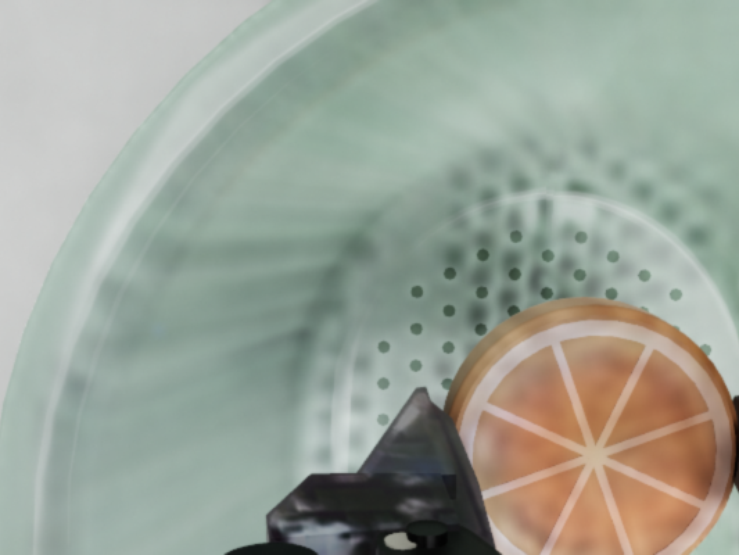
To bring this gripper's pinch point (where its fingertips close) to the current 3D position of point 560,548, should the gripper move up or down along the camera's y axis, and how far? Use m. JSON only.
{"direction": "down", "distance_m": 0.020}

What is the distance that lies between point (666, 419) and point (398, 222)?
7.6cm

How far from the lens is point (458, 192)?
0.727 ft

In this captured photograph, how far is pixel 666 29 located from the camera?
0.148 m

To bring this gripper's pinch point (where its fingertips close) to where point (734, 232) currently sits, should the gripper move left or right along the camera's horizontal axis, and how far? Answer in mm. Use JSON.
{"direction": "right", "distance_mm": 41}

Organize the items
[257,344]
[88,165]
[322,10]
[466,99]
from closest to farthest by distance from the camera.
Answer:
[322,10] < [466,99] < [257,344] < [88,165]

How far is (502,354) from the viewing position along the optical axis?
17.7cm

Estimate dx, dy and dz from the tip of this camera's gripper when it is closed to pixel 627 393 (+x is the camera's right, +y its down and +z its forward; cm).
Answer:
(0.6, -1.0, -2.1)

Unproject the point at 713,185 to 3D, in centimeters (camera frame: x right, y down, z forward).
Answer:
(7.5, -2.0, 20.9)

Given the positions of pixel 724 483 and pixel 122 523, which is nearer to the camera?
pixel 122 523

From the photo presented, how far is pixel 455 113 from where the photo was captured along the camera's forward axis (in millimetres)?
177

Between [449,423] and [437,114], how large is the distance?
5.6 cm

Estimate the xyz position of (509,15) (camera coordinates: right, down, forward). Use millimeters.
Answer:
(20, -37, 137)

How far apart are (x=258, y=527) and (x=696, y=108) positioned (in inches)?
4.85

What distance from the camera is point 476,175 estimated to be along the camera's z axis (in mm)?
220

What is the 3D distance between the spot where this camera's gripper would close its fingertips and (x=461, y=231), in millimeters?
54

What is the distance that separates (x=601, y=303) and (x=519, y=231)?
1.87 inches

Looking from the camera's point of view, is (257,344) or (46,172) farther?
(46,172)

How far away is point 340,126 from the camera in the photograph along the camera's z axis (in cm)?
15.0

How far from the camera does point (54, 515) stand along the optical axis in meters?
0.137

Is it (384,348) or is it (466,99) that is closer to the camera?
(466,99)

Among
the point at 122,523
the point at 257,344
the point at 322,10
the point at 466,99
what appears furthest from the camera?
the point at 257,344

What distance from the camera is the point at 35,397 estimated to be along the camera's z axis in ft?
0.439

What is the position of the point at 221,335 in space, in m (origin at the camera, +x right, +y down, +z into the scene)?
(-0.026, 0.010, 0.172)

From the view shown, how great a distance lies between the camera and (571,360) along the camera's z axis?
177mm

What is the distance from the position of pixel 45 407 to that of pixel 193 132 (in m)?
0.043

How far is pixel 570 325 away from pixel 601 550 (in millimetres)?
44
